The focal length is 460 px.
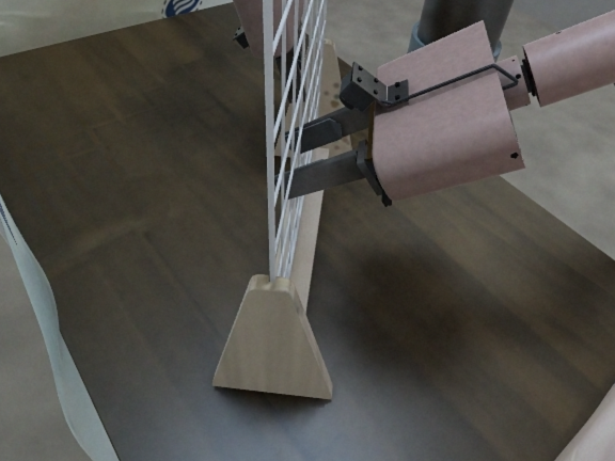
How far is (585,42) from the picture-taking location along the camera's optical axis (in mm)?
285

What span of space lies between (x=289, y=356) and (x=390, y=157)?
204 millimetres

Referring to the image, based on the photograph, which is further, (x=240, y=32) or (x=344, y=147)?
(x=344, y=147)

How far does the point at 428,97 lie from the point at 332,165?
0.091 meters

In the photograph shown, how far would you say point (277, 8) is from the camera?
47.5 centimetres

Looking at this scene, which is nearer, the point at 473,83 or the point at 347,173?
the point at 473,83

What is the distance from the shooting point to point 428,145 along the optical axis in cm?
30.2

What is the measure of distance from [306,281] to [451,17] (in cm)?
55.3

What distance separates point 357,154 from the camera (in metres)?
0.346

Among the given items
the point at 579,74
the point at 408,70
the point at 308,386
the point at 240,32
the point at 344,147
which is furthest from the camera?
the point at 344,147

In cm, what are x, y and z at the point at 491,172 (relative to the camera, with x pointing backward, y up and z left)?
(-30.0, 3.9, -12.3)

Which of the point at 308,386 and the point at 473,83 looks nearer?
the point at 473,83

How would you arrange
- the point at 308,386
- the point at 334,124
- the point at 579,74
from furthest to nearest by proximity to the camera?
the point at 308,386 → the point at 334,124 → the point at 579,74

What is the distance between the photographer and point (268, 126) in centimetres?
23.1

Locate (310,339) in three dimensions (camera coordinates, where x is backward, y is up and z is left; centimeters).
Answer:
(-39.3, -9.1, -0.3)

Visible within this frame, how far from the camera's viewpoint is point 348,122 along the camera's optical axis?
0.411 meters

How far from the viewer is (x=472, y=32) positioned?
349 mm

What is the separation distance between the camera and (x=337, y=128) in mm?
416

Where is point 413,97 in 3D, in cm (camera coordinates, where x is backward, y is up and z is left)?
(-33.2, 9.8, -7.8)

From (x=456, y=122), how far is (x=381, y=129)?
5.9 cm

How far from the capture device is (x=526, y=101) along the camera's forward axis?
319 mm

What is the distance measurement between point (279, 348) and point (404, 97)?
0.232 metres

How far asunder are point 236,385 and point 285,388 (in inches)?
1.98
